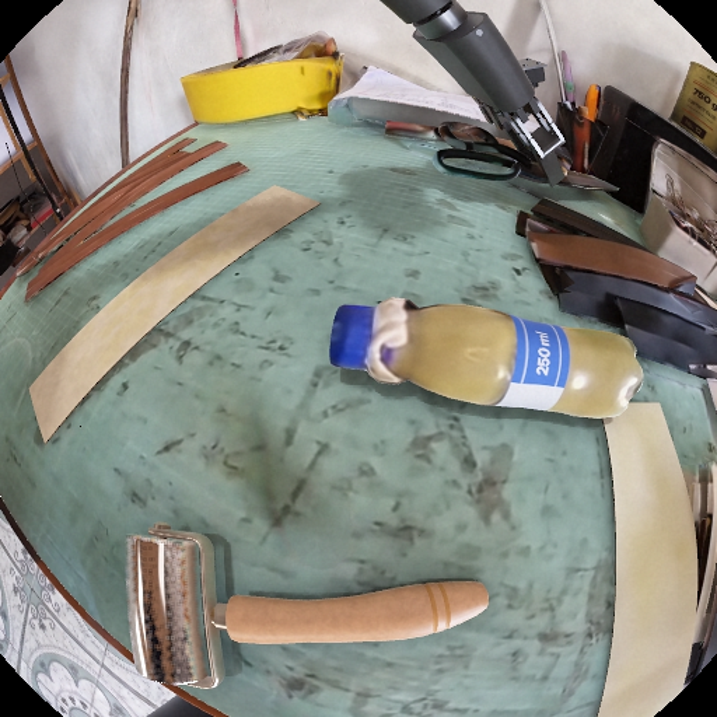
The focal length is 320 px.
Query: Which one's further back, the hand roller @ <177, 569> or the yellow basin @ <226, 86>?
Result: That would be the yellow basin.
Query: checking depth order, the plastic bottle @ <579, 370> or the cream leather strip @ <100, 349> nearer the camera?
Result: The plastic bottle.
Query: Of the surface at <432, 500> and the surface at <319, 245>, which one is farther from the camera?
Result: Probably the surface at <319, 245>.
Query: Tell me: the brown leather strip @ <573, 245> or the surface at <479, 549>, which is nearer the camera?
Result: The surface at <479, 549> is closer.
